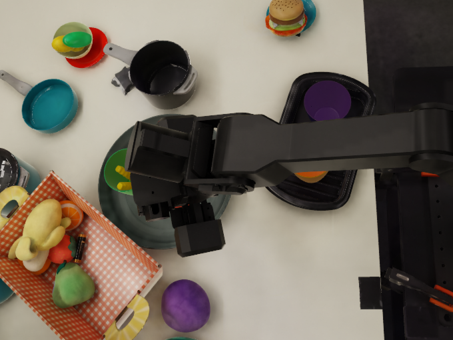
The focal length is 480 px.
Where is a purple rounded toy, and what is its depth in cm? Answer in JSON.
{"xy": [192, 299], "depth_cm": 75.4}
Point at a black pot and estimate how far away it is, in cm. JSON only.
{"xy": [168, 89], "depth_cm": 95.5}
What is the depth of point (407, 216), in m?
0.79
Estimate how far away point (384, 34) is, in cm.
178.5
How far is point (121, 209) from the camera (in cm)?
88.0
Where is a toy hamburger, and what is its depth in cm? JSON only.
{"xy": [292, 9], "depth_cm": 88.3}
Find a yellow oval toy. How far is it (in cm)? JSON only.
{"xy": [70, 44], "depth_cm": 96.2}
